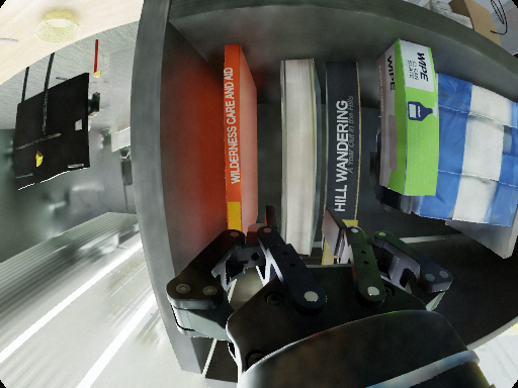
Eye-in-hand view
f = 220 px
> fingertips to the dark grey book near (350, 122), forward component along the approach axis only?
Approx. 6.3 cm.
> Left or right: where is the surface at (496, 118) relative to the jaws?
Right.
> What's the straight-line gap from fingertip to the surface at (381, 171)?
Approx. 10.0 cm.
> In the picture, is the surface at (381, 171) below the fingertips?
No.
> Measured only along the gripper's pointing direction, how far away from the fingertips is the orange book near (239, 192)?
Approx. 2.3 cm.
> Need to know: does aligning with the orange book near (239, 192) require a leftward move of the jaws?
Yes.
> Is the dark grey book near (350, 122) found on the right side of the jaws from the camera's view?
Yes.
